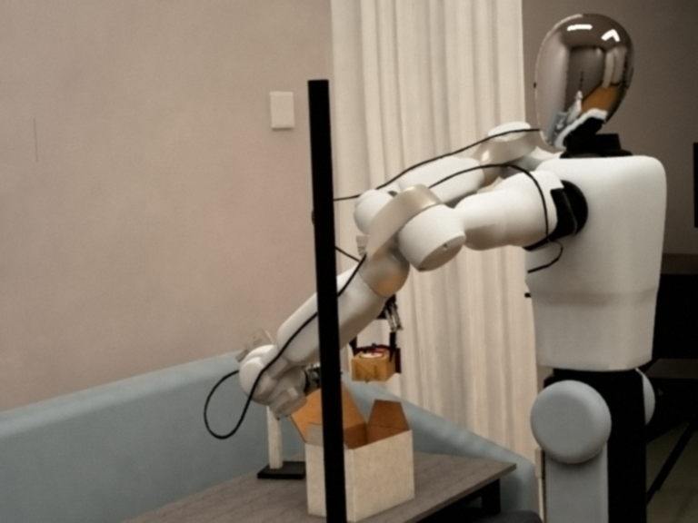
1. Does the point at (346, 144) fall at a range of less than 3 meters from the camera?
No.
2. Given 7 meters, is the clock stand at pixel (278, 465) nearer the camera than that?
Yes.
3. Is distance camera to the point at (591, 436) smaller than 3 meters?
Yes.
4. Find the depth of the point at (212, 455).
Approximately 2.99 meters.
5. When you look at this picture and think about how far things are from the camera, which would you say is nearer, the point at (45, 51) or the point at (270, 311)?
The point at (45, 51).
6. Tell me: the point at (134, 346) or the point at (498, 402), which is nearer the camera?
The point at (134, 346).
